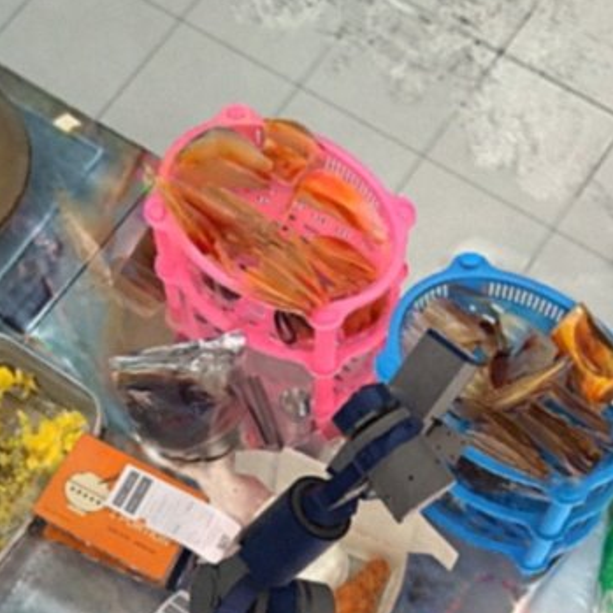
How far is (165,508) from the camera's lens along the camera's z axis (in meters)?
1.762

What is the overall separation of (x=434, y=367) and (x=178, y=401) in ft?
1.904

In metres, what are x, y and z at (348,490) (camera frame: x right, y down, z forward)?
(0.033, 0.144, 1.198)

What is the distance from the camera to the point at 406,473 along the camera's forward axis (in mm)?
1149

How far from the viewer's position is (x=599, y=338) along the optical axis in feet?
5.293

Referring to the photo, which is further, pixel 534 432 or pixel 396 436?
pixel 534 432

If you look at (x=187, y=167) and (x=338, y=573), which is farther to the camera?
(x=338, y=573)

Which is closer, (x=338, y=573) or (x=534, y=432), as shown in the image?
(x=534, y=432)

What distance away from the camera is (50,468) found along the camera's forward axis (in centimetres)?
190.0

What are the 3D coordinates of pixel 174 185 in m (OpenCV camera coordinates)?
(-0.143, -0.131, 1.665)

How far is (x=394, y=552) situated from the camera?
1818 mm

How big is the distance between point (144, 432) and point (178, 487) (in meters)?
0.126

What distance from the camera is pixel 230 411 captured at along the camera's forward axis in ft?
6.164

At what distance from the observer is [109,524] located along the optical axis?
175.5 centimetres

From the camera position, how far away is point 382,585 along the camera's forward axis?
6.014ft

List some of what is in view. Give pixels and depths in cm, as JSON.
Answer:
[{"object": "orange sauce packets", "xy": [243, 230], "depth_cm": 165.7}, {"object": "plastic bag", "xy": [174, 417], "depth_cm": 184.7}]

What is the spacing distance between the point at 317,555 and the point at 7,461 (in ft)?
2.455

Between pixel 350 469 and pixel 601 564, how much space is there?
735mm
